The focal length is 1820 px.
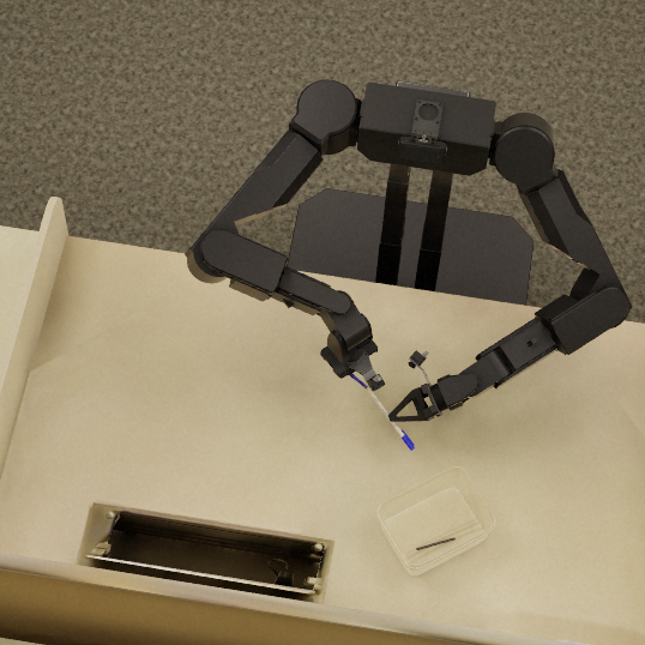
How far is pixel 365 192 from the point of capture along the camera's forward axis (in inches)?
195.42

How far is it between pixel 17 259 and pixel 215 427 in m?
0.595

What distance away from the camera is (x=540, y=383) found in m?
3.888

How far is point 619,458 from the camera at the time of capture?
12.507ft

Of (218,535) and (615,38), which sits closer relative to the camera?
(218,535)

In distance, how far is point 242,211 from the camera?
354.4 cm

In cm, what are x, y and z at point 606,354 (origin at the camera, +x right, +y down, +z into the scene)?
(61.1, 6.8, 392.4)

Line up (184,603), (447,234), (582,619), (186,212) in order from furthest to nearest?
(186,212) > (447,234) > (582,619) > (184,603)

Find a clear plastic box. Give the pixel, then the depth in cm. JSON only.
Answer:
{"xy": [411, 518], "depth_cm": 373.7}

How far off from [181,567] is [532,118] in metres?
1.172

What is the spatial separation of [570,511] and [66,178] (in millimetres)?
1877

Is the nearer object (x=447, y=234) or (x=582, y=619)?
(x=582, y=619)

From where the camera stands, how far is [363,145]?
3.627m

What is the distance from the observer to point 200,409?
3841 millimetres

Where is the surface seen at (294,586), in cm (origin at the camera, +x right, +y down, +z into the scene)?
(-5.8, 54.7, 377.9)

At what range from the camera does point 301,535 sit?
3.717 meters

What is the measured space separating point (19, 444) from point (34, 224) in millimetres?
1220

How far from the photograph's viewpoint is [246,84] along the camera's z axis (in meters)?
5.118
